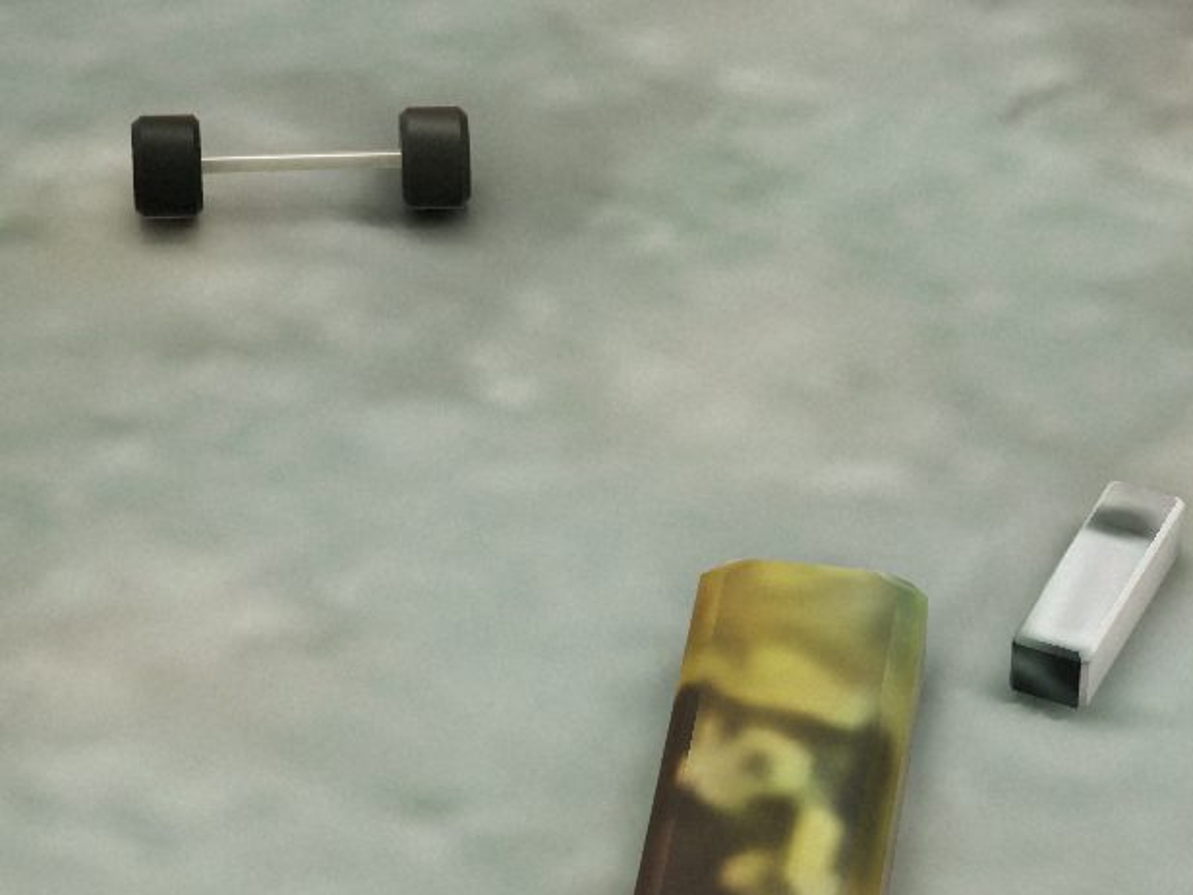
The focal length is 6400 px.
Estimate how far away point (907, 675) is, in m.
0.493
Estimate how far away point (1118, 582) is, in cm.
50.7
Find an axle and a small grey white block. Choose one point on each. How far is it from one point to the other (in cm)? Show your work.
Axle: pixel (434, 182), depth: about 54.4 cm
Small grey white block: pixel (1120, 526), depth: about 51.3 cm
Gap in the image plane: about 6.5 cm
Depth gap = 54.4 - 51.3 = 3.1 cm
Distance = sqrt(gap in the image plane^2 + depth gap^2) = sqrt(6.5^2 + 3.1^2) = 7.2 cm
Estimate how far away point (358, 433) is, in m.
0.526
